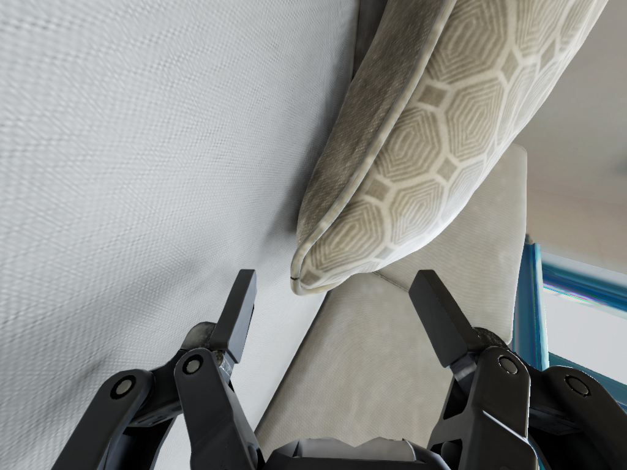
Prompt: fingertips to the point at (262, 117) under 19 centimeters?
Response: Yes

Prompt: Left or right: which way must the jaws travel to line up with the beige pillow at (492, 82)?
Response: Right

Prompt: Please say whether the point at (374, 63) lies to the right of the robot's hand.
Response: Yes

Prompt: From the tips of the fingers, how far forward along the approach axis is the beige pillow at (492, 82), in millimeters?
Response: About 59 millimeters

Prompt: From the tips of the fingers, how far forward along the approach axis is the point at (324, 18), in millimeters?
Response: About 80 millimeters

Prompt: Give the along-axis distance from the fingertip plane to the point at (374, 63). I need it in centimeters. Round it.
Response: About 12 centimeters

